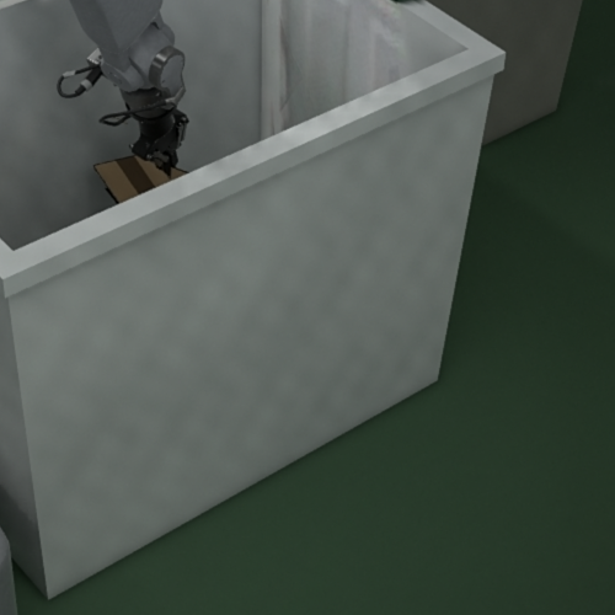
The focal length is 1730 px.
The depth of the surface at (274, 217) is 220 centimetres.
Measured from the camera, the surface at (43, 215) is 260 centimetres away.
The real-world distance between the surface at (43, 215) and the surface at (314, 404) is approximately 50 centimetres.
In terms of distance to the camera, between the surface at (314, 404) and the surface at (234, 256) the larger belongs to the surface at (314, 404).
The camera's distance to the surface at (181, 440) comes out to 235 centimetres.
From the viewpoint of this photo, the surface at (249, 230) is 218 centimetres away.
